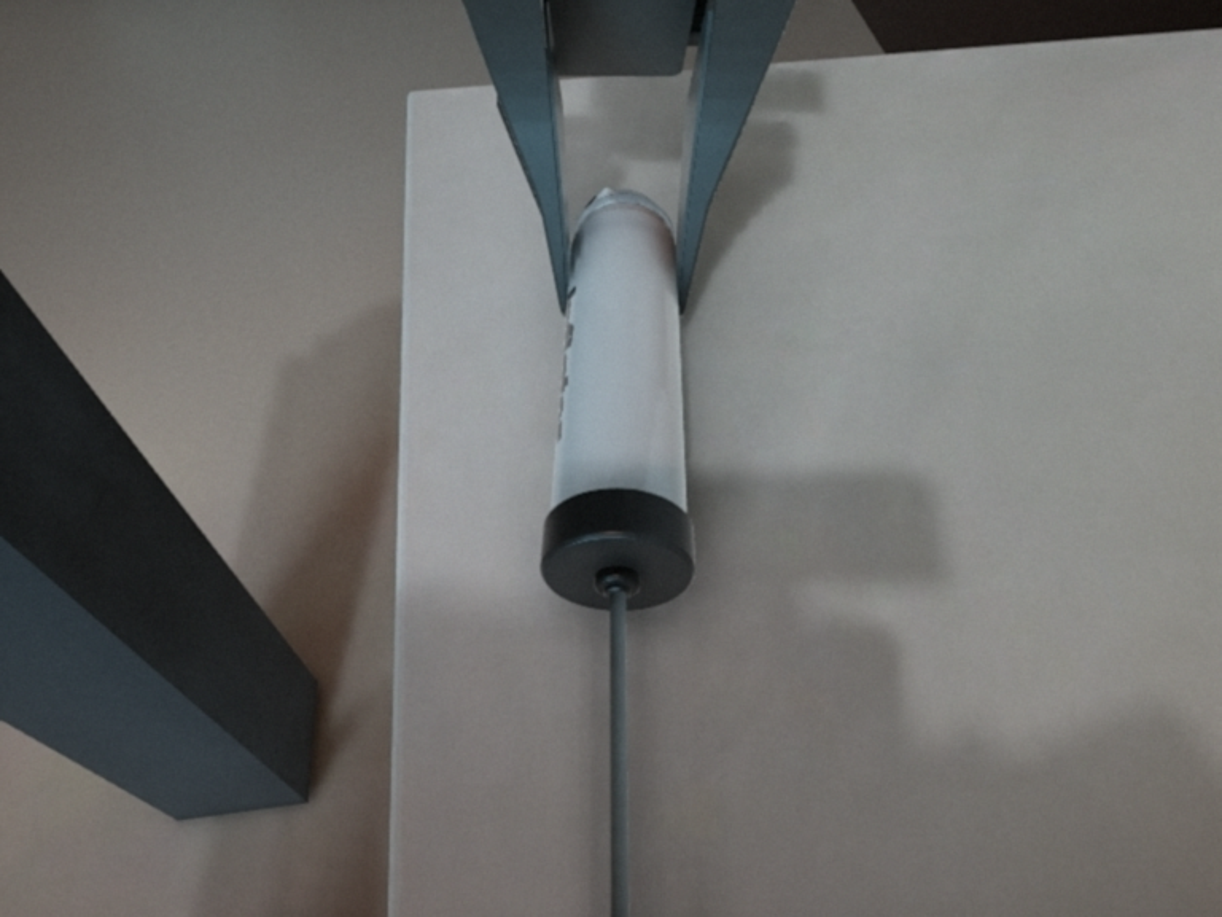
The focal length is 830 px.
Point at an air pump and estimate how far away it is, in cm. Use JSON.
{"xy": [622, 556], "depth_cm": 19.4}
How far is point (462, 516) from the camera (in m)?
0.236
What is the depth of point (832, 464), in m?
0.246
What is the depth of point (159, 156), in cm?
164.1
